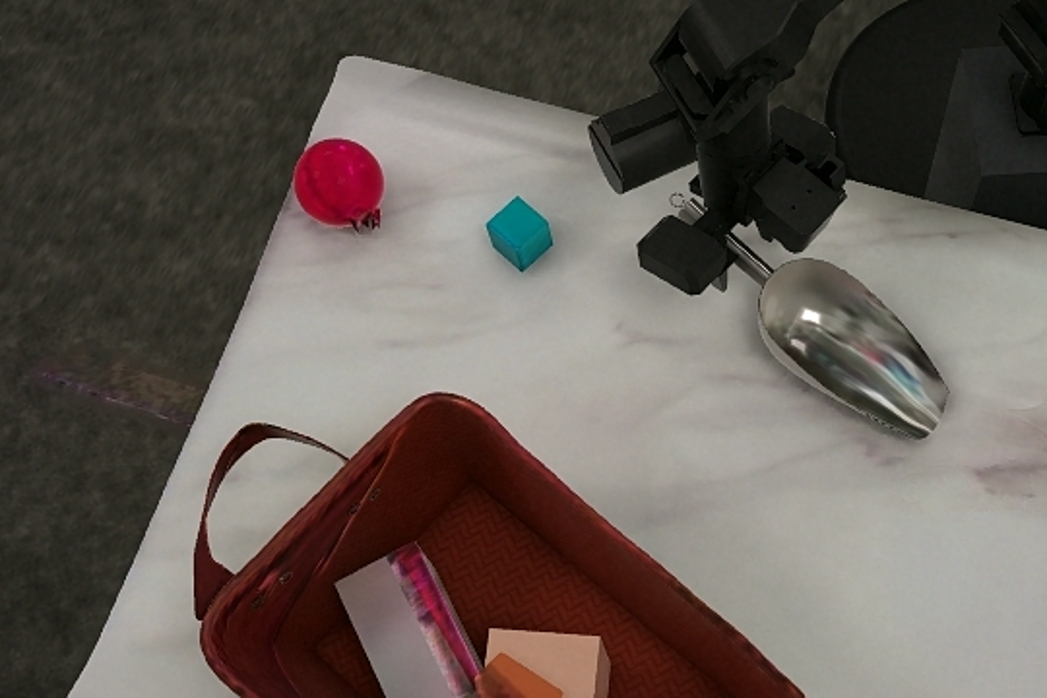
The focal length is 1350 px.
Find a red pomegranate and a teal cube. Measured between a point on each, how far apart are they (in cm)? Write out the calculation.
Red pomegranate: pixel (342, 165), depth ≈ 117.8 cm
Teal cube: pixel (512, 222), depth ≈ 118.0 cm
Offset across the image ≈ 15.6 cm
Depth offset = 118.0 − 117.8 = 0.2 cm
Total distance = √(offset across the image² + depth offset²) = √(15.6² + 0.2²) = 15.6 cm
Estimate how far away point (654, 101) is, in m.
0.951
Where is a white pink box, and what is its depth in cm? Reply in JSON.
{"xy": [404, 654], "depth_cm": 98.9}
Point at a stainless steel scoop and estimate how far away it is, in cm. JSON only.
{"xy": [856, 351], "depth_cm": 114.7}
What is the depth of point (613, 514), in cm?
110.6
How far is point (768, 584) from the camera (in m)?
1.073
